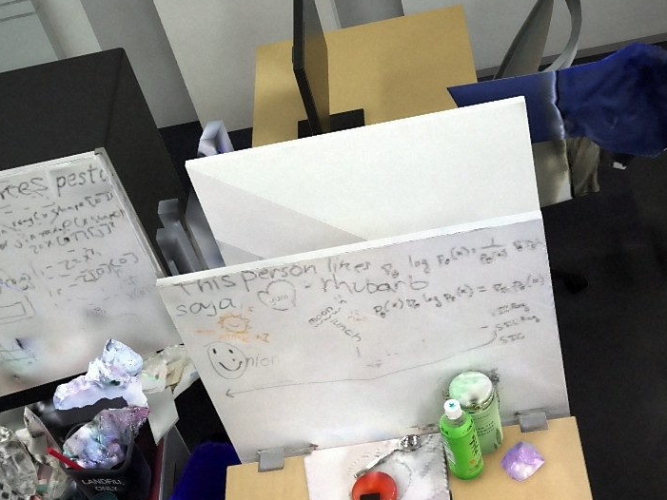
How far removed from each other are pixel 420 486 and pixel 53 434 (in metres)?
0.97

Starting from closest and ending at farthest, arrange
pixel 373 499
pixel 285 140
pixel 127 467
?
pixel 373 499, pixel 127 467, pixel 285 140

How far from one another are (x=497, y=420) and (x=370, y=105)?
1.22 m

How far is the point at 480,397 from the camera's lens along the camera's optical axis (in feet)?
7.30

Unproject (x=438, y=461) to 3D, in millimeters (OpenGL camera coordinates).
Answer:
(211, -428, -2343)

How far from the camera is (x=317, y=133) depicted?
279.7 centimetres

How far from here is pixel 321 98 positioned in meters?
2.88

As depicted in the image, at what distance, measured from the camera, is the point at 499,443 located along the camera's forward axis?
7.641 ft

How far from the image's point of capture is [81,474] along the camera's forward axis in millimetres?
2573

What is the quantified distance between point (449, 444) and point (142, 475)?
0.79 metres

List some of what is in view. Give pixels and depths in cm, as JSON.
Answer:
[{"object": "purple wrapper", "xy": [517, 465], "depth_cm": 229.4}, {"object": "green bottle", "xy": [468, 447], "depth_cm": 222.2}]

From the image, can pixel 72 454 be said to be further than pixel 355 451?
Yes

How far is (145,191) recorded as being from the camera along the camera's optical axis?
10.916 ft

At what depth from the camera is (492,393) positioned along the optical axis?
2240 millimetres

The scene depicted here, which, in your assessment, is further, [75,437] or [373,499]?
[75,437]

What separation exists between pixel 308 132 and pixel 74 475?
3.766 ft

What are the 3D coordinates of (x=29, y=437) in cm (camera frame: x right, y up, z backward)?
(-70.7, -43.6, -266.4)

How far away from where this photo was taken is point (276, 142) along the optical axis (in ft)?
10.51
